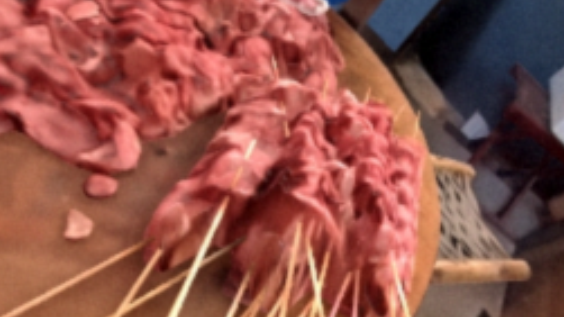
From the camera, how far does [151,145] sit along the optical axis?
0.290 metres

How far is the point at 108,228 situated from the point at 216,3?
7.39 inches

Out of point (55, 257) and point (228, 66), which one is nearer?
point (55, 257)

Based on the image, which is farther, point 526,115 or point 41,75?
point 526,115

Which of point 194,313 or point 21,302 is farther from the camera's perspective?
point 194,313

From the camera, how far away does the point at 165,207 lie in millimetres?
229

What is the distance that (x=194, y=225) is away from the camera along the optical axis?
0.761 ft

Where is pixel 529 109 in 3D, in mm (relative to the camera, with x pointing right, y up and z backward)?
(616, 126, -899)

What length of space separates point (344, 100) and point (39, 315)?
21.3 cm

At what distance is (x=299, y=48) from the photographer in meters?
0.374

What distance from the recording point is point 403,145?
322mm

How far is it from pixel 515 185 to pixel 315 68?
1138 millimetres

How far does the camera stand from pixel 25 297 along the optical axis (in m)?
0.213

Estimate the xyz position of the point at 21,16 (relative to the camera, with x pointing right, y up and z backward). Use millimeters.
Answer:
(-137, 77, -274)

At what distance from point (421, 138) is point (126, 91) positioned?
0.304 m

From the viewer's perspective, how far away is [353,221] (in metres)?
0.242

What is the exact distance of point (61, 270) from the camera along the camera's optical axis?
8.87 inches

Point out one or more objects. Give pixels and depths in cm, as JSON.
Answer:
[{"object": "dark red stool", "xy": [529, 104], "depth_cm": 91.7}, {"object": "meat skewer", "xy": [380, 304], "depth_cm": 23.2}]
